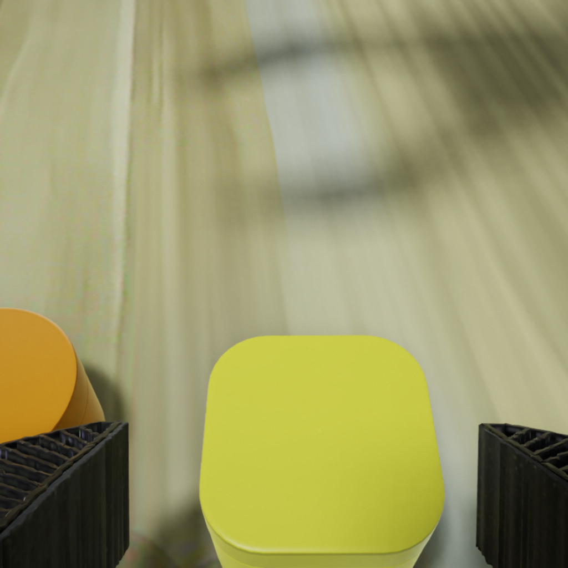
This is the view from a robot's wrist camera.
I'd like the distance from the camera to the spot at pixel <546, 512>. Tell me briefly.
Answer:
Maybe 95mm.
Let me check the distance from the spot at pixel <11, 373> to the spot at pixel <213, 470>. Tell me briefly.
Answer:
Close to 61mm.
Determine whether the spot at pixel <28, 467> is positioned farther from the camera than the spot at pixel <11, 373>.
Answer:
no
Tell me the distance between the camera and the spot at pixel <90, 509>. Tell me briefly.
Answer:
About 103mm from the camera.
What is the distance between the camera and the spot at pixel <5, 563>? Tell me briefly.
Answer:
Looks like 73mm.
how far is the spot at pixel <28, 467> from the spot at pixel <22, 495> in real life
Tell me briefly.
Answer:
approx 11mm
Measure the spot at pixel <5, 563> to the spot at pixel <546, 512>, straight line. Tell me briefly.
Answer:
I'd say 76mm.
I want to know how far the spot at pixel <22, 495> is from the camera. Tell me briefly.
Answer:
86mm or so.
